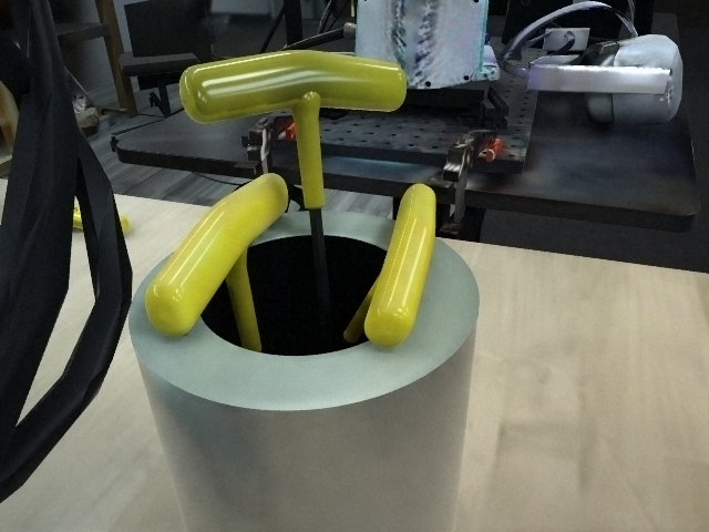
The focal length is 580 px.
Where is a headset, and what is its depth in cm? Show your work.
Position in the image: (653, 71)
Edges: (526, 27), (680, 104)
Size in pixels = sqrt((680 - 526)**2 + (104 - 27)**2) = 172 px
Real size ~ 18.6 cm
Distance from the camera = focal length * real size / size in pixels = 580 * 18.6 / 172 = 62.7 cm
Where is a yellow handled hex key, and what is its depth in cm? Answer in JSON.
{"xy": [192, 270], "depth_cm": 15.3}
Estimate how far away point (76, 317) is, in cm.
42.7
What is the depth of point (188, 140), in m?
0.665
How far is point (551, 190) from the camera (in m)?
0.530
